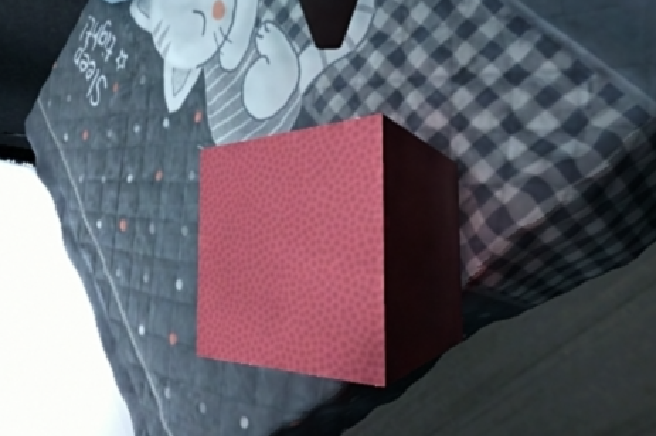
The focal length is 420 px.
* **estimated width of the red cube seen at <346, 239>:** 134 mm
